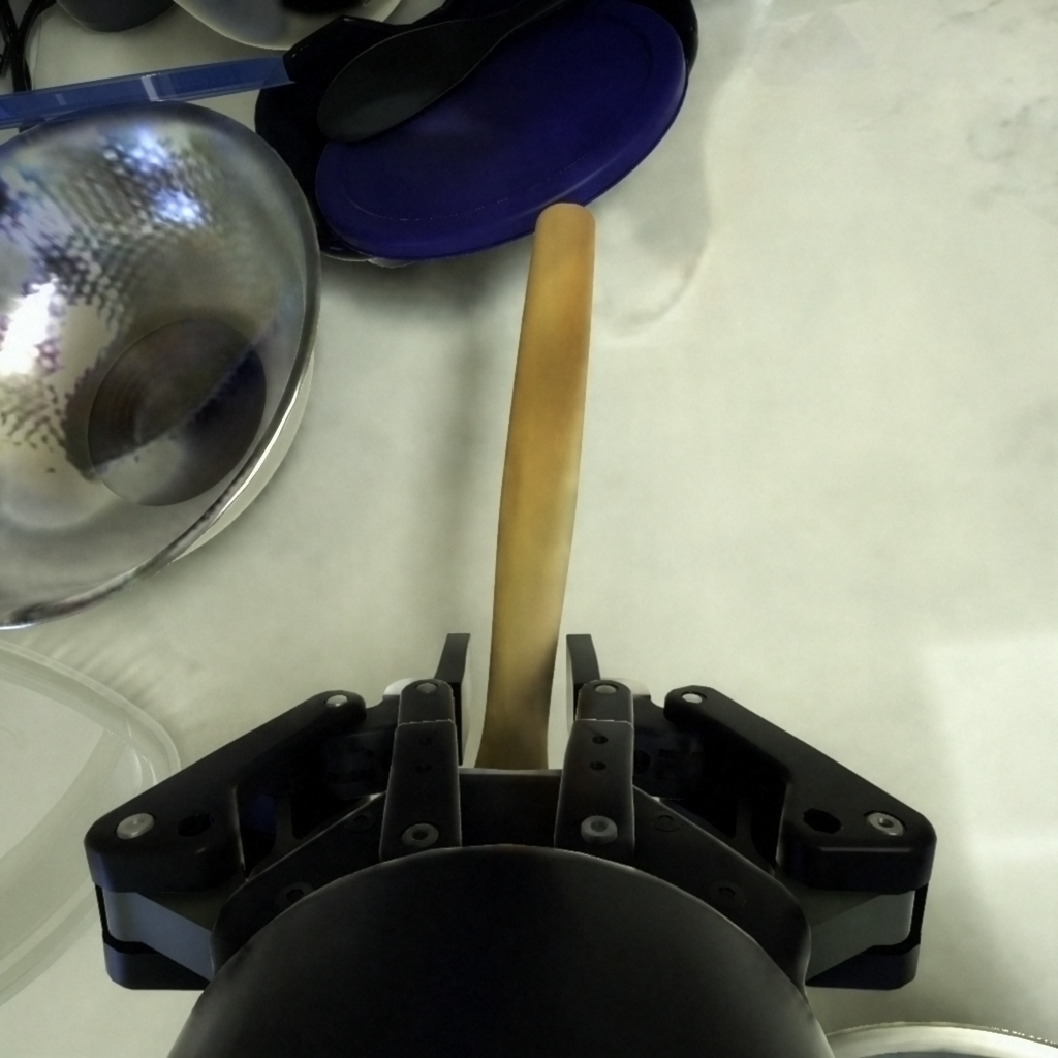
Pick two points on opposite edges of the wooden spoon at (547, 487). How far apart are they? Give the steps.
Actual span ≈ 2.4 cm
Edges: (502, 483), (577, 490)
Span in pixels = √((577 - 502)² + (490 - 483)²) = 75 px
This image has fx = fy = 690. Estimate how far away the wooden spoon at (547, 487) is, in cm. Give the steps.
Depth = focal length × actual span / span in pixels = 690 × 2.4 / 75 = 22.1 cm
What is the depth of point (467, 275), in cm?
37.2
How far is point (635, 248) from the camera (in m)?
0.35
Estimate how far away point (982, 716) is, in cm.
27.0
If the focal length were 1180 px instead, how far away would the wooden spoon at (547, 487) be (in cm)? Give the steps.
Depth = focal length × actual span / span in pixels = 1180 × 2.4 / 75 = 37.8 cm
